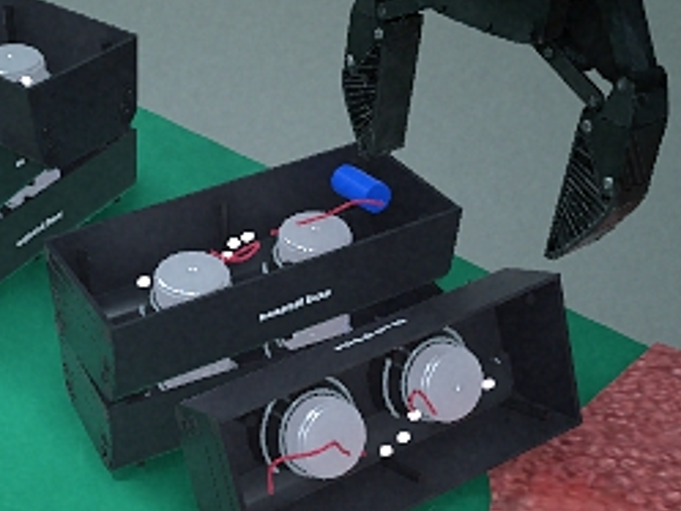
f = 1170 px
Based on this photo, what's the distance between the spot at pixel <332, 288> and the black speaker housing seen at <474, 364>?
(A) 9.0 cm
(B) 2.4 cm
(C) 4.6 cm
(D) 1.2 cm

(A) 9.0 cm

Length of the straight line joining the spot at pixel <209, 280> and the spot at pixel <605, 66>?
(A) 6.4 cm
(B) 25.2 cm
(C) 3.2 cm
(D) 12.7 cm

(B) 25.2 cm

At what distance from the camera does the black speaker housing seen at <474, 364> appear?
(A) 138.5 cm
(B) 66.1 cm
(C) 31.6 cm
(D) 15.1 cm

(B) 66.1 cm

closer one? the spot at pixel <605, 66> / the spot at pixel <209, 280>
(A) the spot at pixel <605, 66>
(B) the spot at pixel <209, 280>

(A) the spot at pixel <605, 66>

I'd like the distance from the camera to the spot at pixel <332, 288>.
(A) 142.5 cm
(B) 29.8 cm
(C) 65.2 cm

(C) 65.2 cm

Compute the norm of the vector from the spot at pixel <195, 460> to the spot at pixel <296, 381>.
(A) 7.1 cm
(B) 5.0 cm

(A) 7.1 cm

